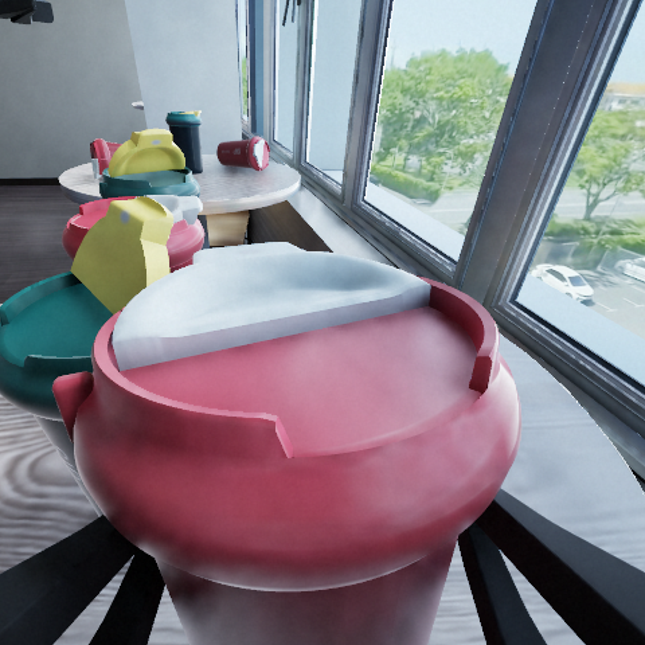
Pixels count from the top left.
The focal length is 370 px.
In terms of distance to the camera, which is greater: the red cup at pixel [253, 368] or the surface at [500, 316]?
surface at [500, 316]
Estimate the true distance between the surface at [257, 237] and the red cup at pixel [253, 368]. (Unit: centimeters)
186.4
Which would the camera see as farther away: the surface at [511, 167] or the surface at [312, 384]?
surface at [511, 167]
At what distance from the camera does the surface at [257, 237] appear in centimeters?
185.2
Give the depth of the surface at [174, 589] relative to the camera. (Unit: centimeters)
6.6
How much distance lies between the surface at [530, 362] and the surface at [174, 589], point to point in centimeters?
38.2
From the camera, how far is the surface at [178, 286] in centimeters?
8.3
